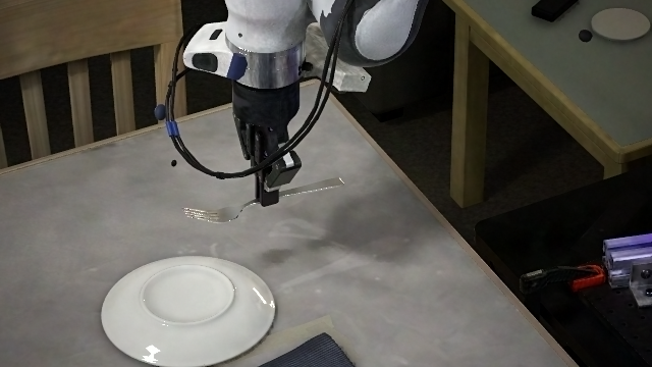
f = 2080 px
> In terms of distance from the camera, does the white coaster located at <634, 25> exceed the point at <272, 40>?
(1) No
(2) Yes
(2) Yes
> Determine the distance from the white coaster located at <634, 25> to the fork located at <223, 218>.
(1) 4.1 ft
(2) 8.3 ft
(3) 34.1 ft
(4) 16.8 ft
(1) 4.1 ft
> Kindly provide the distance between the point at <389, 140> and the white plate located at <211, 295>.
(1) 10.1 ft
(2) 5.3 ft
(2) 5.3 ft
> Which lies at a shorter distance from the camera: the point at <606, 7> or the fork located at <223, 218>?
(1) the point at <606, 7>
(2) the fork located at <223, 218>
(2) the fork located at <223, 218>
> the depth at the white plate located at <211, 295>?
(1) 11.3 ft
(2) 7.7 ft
(2) 7.7 ft
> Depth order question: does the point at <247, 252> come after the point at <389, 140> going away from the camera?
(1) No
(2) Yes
(1) No
